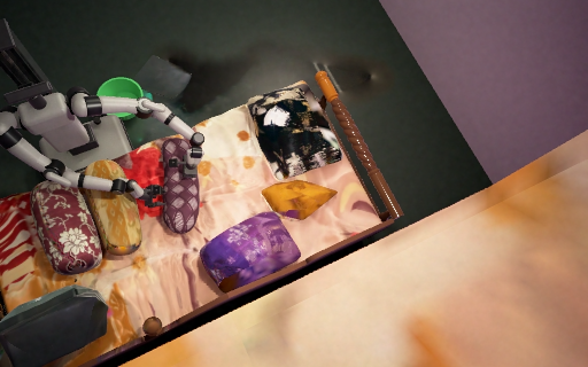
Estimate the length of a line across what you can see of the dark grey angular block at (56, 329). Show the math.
Real size: about 27.3 cm
Opposite edges: (41, 296), (68, 354)
Size in pixels = sqrt((68 - 41)^2 + (354 - 296)^2) = 64 px
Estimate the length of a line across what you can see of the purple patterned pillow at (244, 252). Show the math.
Real size: about 45.6 cm
Opposite edges: (206, 272), (288, 231)
Size in pixels = sqrt((288 - 206)^2 + (272 - 231)^2) = 92 px
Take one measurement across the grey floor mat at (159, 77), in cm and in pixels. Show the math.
Real size: about 32.0 cm
Opposite edges: (141, 68), (182, 89)
Size in pixels = sqrt((182 - 141)^2 + (89 - 68)^2) = 46 px
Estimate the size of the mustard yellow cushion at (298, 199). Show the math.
Real size: about 33.0 cm
Opposite edges: (261, 190), (321, 205)
Size in pixels = sqrt((321 - 261)^2 + (205 - 190)^2) = 62 px
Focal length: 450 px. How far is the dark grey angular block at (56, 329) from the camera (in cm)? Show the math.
Depth = focal length * real size / size in pixels = 450 * 27.3 / 64 = 192.0 cm
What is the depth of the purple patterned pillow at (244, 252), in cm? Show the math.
Depth = focal length * real size / size in pixels = 450 * 45.6 / 92 = 223.0 cm
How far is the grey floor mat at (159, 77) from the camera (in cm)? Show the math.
Depth = focal length * real size / size in pixels = 450 * 32.0 / 46 = 313.0 cm
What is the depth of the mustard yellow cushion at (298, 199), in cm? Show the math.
Depth = focal length * real size / size in pixels = 450 * 33.0 / 62 = 239.5 cm
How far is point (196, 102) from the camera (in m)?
3.049
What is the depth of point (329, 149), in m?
2.445
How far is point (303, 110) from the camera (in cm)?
247.4
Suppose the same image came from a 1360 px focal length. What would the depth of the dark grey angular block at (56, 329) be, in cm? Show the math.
Depth = focal length * real size / size in pixels = 1360 * 27.3 / 64 = 580.1 cm
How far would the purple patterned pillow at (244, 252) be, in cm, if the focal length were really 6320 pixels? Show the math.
Depth = focal length * real size / size in pixels = 6320 * 45.6 / 92 = 3132.5 cm
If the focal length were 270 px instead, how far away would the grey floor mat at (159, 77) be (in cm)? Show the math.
Depth = focal length * real size / size in pixels = 270 * 32.0 / 46 = 187.8 cm
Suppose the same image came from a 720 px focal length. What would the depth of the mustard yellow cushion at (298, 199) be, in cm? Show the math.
Depth = focal length * real size / size in pixels = 720 * 33.0 / 62 = 383.2 cm
